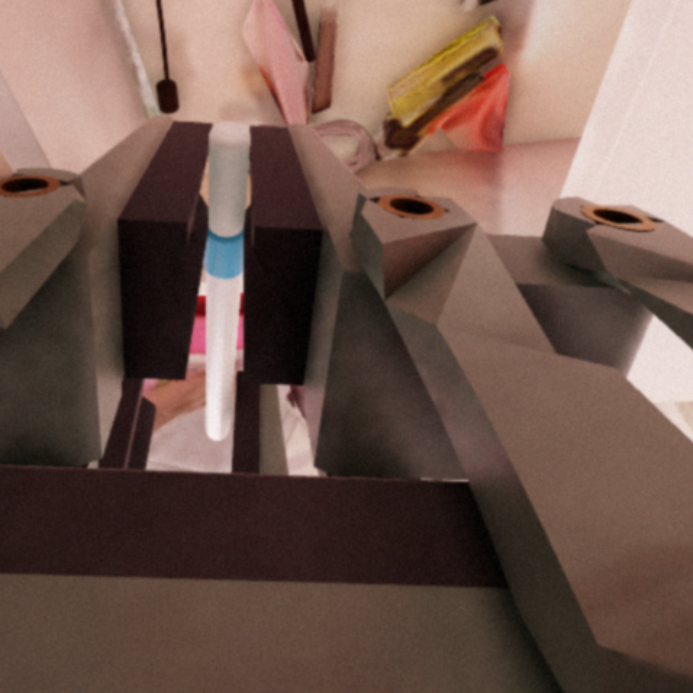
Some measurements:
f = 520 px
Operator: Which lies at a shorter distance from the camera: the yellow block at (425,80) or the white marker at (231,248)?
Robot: the white marker
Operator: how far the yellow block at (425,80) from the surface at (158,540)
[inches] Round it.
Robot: 11 inches
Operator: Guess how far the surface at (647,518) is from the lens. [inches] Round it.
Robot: 1 inch
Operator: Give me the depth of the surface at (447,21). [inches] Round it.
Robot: 10 inches
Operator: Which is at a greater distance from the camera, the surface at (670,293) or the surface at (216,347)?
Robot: the surface at (216,347)
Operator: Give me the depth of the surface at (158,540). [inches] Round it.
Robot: 1 inch
